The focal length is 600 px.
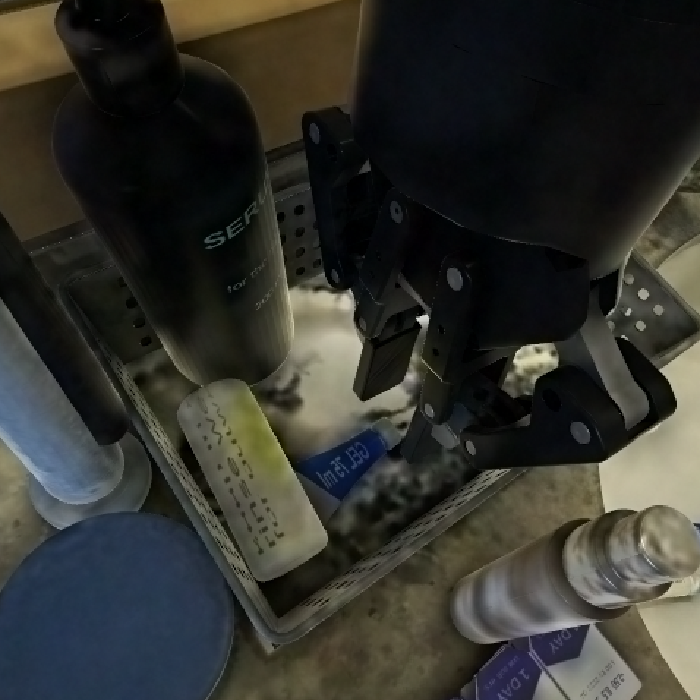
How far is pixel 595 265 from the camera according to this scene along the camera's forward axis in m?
0.124

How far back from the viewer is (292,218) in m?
0.275

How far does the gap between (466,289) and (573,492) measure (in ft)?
0.570

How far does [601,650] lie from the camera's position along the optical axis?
0.231 metres

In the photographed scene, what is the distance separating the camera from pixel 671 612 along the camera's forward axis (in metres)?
0.391

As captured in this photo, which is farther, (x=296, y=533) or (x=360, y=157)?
(x=296, y=533)

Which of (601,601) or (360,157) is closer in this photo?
(601,601)

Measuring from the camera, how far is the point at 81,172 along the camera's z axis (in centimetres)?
16.6

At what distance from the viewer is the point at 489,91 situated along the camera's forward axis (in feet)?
0.318

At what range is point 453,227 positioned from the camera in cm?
15.1

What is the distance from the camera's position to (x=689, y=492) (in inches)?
18.02

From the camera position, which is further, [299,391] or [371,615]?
[299,391]

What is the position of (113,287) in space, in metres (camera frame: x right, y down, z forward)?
(-0.091, -0.024, 0.241)

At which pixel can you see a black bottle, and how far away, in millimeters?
(210, 281), 199 millimeters

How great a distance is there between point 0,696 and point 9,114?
0.158m

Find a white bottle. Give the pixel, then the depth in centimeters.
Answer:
[276, 530], 21.7 centimeters

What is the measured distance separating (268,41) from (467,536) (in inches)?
8.11

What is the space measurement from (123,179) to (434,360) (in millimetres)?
95

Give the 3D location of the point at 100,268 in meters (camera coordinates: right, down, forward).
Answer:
(-0.092, -0.030, 0.231)
